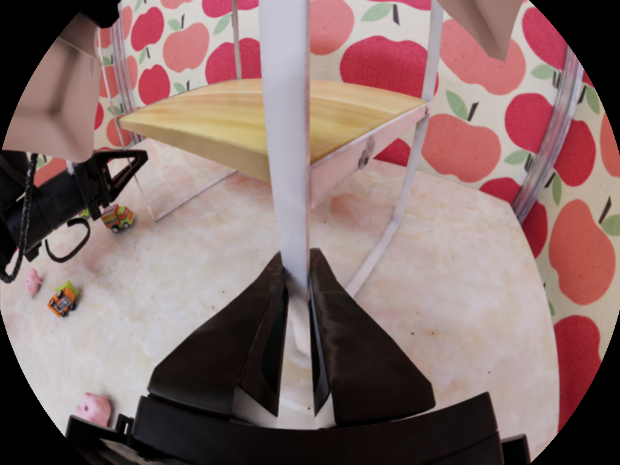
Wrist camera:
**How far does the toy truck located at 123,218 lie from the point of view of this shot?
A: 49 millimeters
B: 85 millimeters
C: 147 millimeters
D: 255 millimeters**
D

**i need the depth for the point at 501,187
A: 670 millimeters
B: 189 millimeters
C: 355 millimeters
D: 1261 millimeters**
C

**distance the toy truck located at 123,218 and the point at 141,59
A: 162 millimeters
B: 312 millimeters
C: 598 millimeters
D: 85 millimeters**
C

